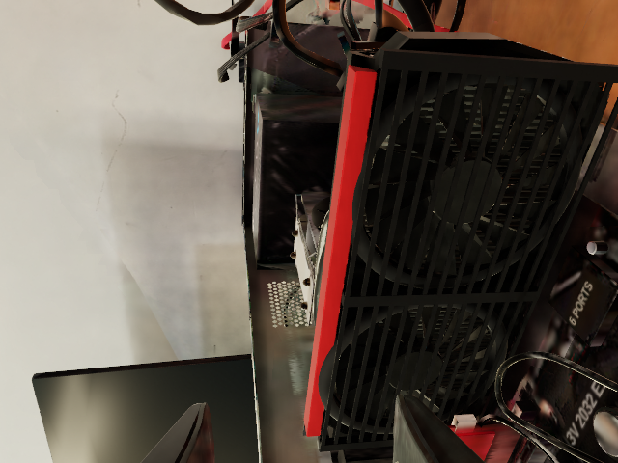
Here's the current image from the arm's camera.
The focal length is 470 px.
For this photo, is point (204,445) or point (454,121) closer to the camera?
point (204,445)
How far is point (478,135) from where the picture was taken?
196 mm
I need to know which is nearer the camera, point (487,35) or point (522,343).
point (487,35)
is the camera less than 120 mm away from point (376,410)
no
the camera and point (456,189) more than 100 mm apart?
yes
Distance from point (487,35) to point (456,189)?
60 mm
